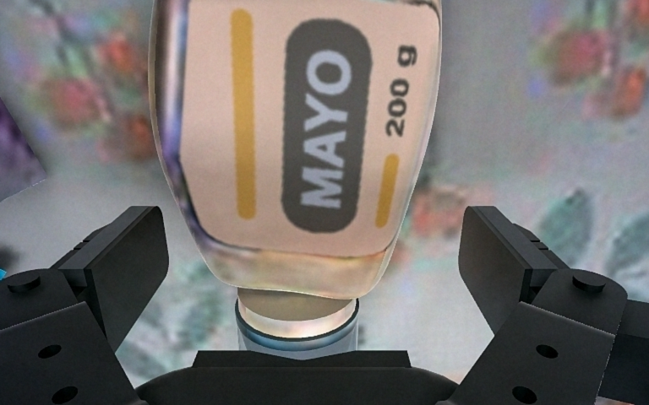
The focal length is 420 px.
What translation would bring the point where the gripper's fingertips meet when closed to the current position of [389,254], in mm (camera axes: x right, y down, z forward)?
(23, 8, 4)

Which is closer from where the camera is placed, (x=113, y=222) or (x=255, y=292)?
(x=113, y=222)

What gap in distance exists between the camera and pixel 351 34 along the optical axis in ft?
0.328

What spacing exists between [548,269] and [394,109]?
0.052 metres

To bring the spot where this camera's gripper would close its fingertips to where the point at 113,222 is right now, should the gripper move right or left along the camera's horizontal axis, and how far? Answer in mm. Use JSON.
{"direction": "left", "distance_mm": 49}

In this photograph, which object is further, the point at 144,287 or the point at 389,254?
the point at 389,254

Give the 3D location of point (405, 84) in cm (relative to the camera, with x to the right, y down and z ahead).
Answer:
(2.0, -3.0, 10.6)

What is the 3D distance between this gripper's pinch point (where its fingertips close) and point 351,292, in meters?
0.023

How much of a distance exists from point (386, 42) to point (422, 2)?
1.3 cm

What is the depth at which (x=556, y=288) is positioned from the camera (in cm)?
7.4

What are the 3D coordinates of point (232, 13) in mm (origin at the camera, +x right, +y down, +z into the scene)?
(-21, -44, 98)

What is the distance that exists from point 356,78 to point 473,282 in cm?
6.1

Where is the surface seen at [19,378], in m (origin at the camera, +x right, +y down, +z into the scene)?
(-0.035, 0.020, 0.048)

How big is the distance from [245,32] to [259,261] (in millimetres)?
62

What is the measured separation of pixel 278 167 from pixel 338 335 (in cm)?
5.7

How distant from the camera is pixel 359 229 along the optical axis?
0.119 meters

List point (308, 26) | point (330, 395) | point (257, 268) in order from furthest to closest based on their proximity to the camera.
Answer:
point (257, 268) → point (308, 26) → point (330, 395)

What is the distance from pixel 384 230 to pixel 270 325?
0.044m

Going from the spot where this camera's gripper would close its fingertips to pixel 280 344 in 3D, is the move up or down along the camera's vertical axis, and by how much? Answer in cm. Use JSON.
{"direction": "down", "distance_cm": 3.5}

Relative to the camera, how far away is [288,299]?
0.135 meters

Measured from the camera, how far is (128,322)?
9.9 centimetres

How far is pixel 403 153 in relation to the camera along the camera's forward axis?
0.114 metres

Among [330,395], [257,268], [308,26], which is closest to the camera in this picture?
[330,395]

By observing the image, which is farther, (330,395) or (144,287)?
(144,287)

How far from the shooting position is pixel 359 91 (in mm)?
105

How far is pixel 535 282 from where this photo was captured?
0.275 ft

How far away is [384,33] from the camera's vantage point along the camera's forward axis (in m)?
0.100
